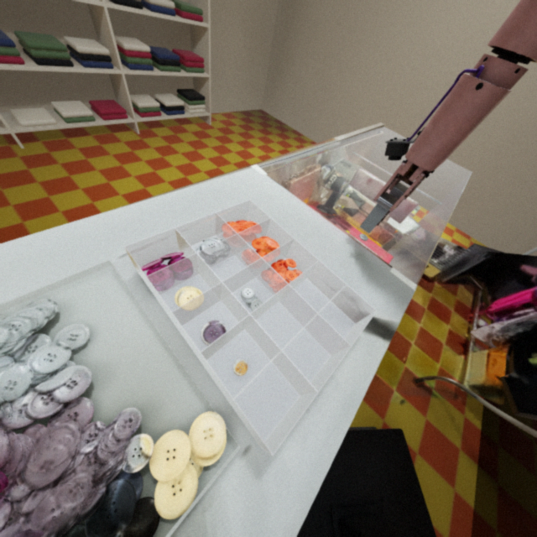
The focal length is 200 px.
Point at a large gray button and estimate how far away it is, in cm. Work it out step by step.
Pixel: (65, 336)
Endpoints: (61, 329), (86, 342)
Span in the image = √((86 − 61)² + (342 − 329)²) = 28 px
True span ≈ 2.7 cm
Distance from the camera = focal length × true span ÷ span in the image = 200 × 2.7 ÷ 28 = 19.3 cm
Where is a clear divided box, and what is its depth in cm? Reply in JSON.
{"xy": [267, 339], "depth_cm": 19.7}
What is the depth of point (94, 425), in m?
0.158
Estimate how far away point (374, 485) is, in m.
0.713
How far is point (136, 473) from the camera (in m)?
0.150
